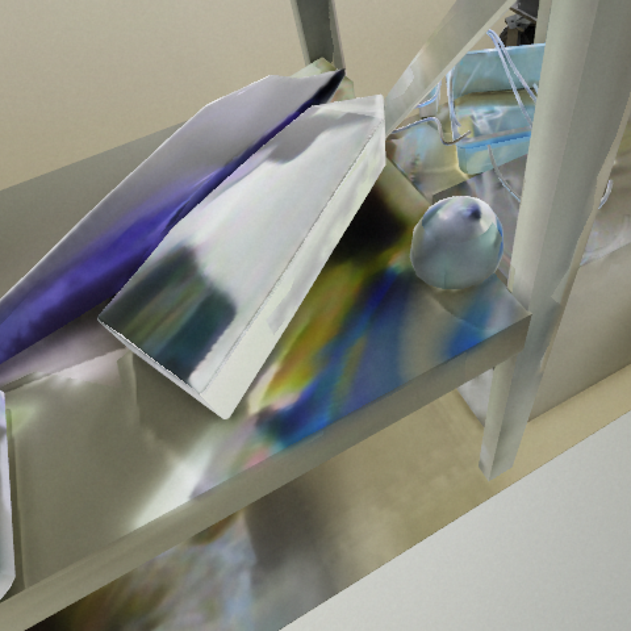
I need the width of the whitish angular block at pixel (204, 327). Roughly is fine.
Looks like 13 cm.
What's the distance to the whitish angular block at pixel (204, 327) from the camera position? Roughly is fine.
37 cm from the camera.
